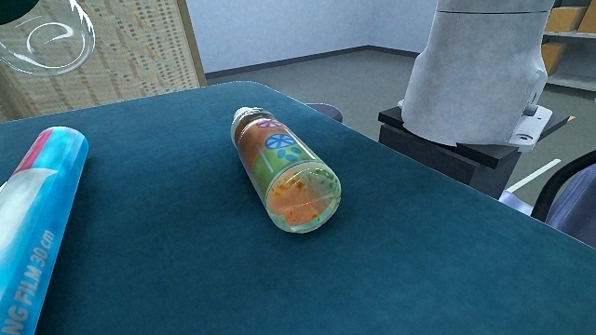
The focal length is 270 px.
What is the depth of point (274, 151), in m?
0.218
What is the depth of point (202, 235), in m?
0.225
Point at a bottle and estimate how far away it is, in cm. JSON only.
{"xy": [288, 168], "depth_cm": 19.4}
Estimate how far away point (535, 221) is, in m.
0.228
